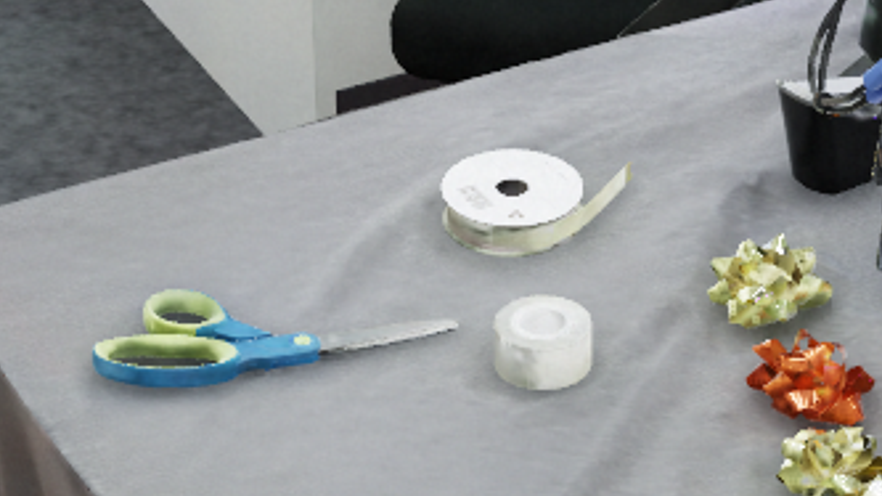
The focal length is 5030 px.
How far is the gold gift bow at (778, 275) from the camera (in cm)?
288.8
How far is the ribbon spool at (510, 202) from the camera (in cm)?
296.1
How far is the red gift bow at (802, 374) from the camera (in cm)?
268.8
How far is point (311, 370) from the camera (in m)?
2.781
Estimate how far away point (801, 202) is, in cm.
291.5
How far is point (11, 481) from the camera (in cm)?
284.1
